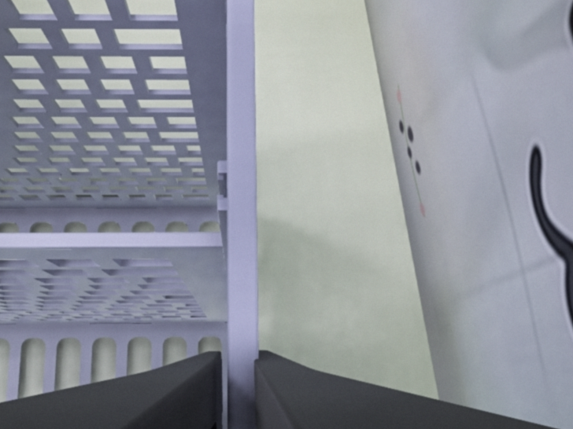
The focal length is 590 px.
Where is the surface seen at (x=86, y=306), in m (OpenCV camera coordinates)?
(-0.097, 0.044, 0.278)

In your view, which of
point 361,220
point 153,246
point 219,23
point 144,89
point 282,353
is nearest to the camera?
point 153,246

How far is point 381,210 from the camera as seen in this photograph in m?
0.422

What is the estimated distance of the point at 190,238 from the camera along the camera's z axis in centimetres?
13.6

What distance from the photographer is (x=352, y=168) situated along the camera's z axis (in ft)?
1.406

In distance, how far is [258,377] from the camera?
7.6 centimetres

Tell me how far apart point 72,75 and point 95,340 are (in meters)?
0.215

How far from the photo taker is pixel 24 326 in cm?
37.5

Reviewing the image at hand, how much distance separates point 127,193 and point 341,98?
0.175 m

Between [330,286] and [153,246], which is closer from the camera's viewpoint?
[153,246]

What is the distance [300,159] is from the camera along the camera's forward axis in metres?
0.427

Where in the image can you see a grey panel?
(243, 157)

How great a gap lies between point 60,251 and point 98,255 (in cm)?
1.0

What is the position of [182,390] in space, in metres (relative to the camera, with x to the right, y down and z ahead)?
(-0.011, 0.018, 0.059)

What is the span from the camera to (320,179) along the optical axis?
0.424 metres

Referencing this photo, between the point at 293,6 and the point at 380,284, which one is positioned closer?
the point at 380,284

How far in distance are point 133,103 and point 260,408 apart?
0.193 metres

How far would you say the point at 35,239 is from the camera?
0.133 meters
